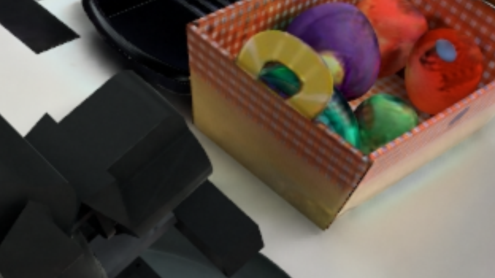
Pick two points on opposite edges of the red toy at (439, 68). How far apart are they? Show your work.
Actual size ≈ 6.9 cm
Endpoints: (406, 88), (478, 46)
Apparent size = √((478 − 406)² + (88 − 46)²) = 83 px
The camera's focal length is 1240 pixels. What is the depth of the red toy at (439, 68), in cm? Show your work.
Depth = focal length × actual size ÷ apparent size = 1240 × 6.9 ÷ 83 = 103.1 cm
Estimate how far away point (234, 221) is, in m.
0.612
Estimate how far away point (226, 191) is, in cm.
94.8
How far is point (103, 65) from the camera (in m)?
1.038
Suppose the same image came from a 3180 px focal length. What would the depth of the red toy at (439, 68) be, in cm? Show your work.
Depth = focal length × actual size ÷ apparent size = 3180 × 6.9 ÷ 83 = 264.4 cm
